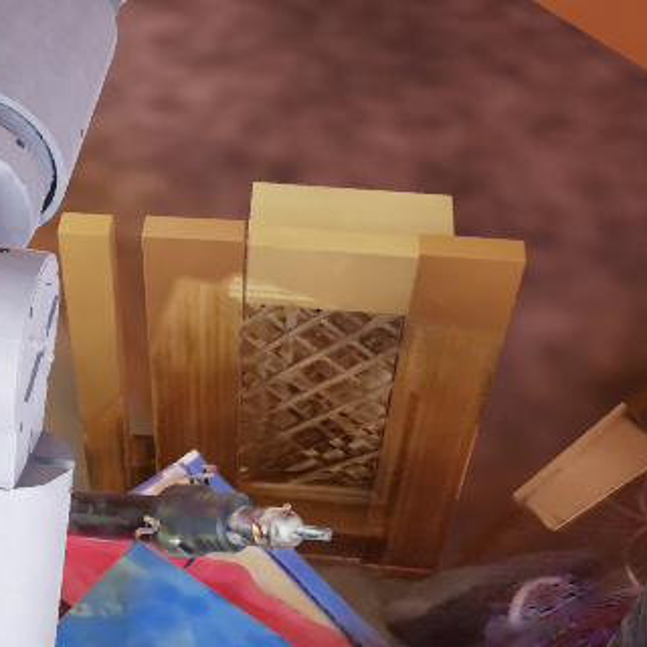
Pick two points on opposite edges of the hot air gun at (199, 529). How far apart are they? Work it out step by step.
Physical size ≈ 4.4 cm
Edges: (199, 483), (199, 557)
Apparent size = 557 - 483 = 74 px
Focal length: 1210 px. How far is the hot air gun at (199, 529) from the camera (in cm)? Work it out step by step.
Distance = focal length · physical size / apparent size = 1210 · 4.4 / 74 = 71.9 cm
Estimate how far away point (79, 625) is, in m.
0.67
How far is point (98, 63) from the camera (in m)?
0.50
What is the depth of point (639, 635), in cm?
98.4
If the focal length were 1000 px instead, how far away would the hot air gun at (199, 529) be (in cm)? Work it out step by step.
Distance = focal length · physical size / apparent size = 1000 · 4.4 / 74 = 59.5 cm
